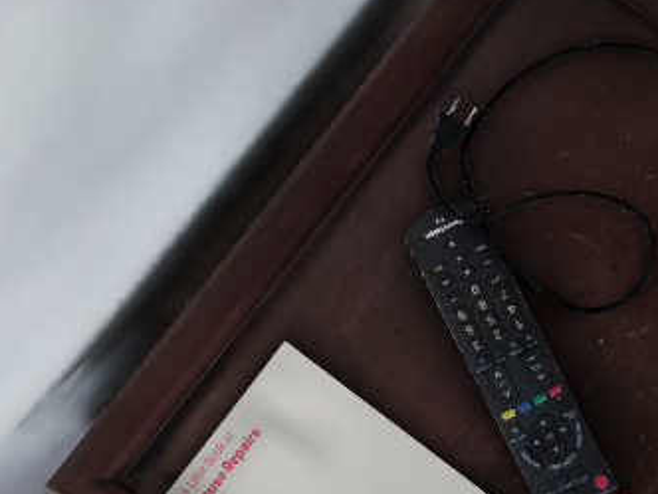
Operator: how far is it the black tv remote at (x=472, y=268) to the point at (x=512, y=235)
Robot: 5 cm
Operator: how far is it the point at (x=179, y=344) to the point at (x=540, y=127)
Robot: 27 cm
Operator: how far is it the point at (x=411, y=485) to the point at (x=219, y=368)
Robot: 14 cm
Operator: how far is it the point at (x=328, y=479) to the point at (x=88, y=40)
Robot: 42 cm
